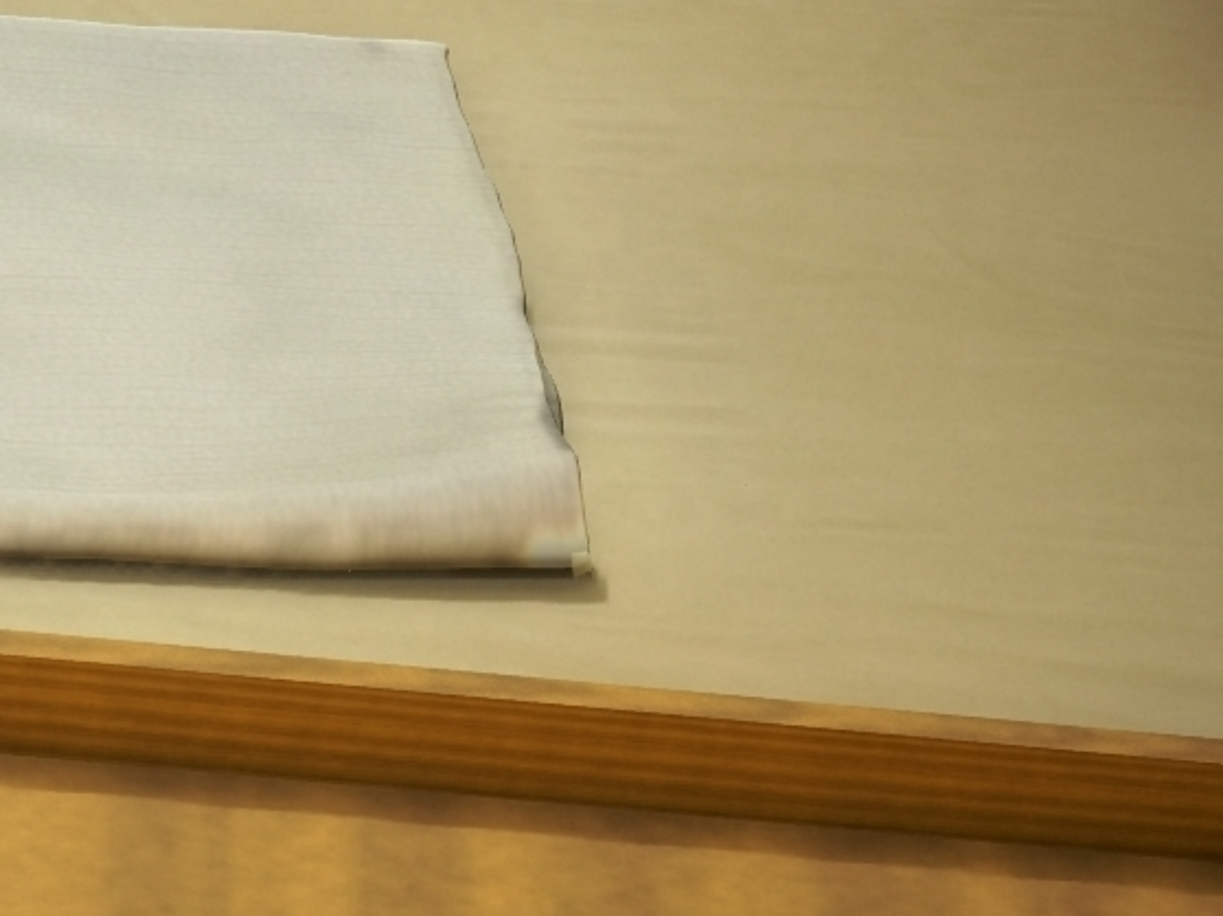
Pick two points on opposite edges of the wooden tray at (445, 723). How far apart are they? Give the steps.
Actual size ~ 1.9 cm
Edge pixels: (439, 792), (450, 670)
Size in the image = sqrt((450 - 439)**2 + (792 - 670)**2) = 122 px
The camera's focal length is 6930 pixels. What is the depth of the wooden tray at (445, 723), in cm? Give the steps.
Depth = focal length * actual size / size in the image = 6930 * 1.9 / 122 = 107.9 cm
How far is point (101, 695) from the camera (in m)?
1.04
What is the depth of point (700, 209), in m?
1.27
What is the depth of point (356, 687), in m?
1.04
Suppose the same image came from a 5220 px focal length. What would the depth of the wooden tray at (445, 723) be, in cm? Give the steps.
Depth = focal length * actual size / size in the image = 5220 * 1.9 / 122 = 81.3 cm
